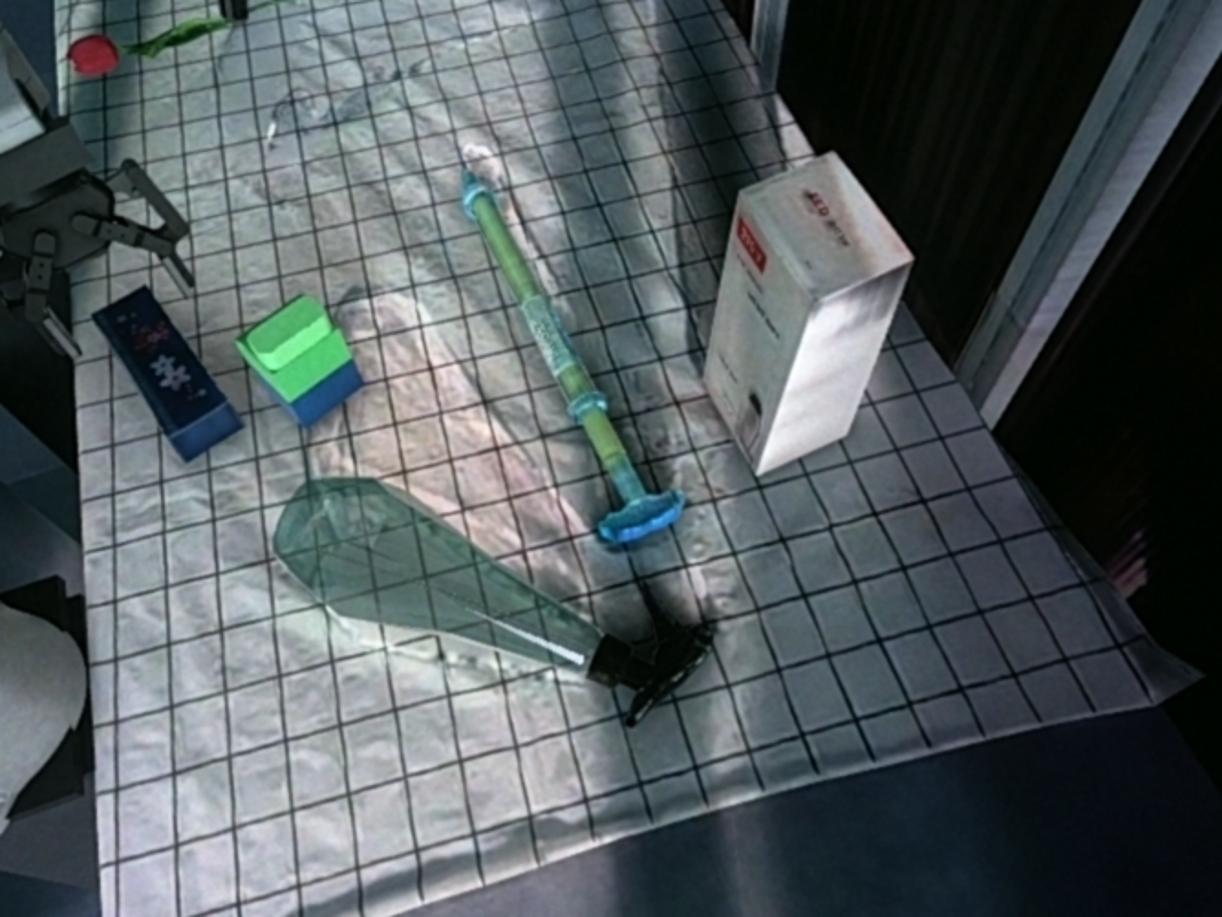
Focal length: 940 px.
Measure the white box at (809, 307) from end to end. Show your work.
Physical size ≈ 23.3 cm
Endpoints: (778, 466), (839, 159)
Size in pixels = √((839 − 778)² + (466 − 159)²) = 313 px
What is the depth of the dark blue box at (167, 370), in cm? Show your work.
Physical size ≈ 5.3 cm
Endpoints: (137, 390), (195, 353)
Size in pixels = √((195 − 137)² + (390 − 353)²) = 69 px
Depth = focal length × physical size ÷ size in pixels = 940 × 5.3 ÷ 69 = 72.2 cm
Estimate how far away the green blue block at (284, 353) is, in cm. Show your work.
Physical size ≈ 7.1 cm
Endpoints: (259, 372), (331, 321)
Size in pixels = √((331 − 259)² + (372 − 321)²) = 88 px
Depth = focal length × physical size ÷ size in pixels = 940 × 7.1 ÷ 88 = 75.8 cm
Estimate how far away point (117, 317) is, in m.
0.789
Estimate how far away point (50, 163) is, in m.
0.578
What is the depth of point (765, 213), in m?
0.581
